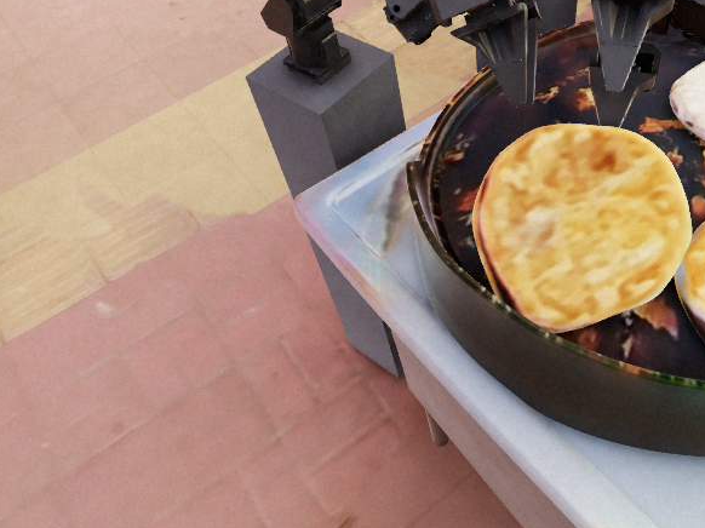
the golden pancake seen at (566,236) depth (from camera): 546mm
the spot at (632,13) camera distance: 461mm
farther of the spot at (246,280) and the spot at (325,80): the spot at (246,280)
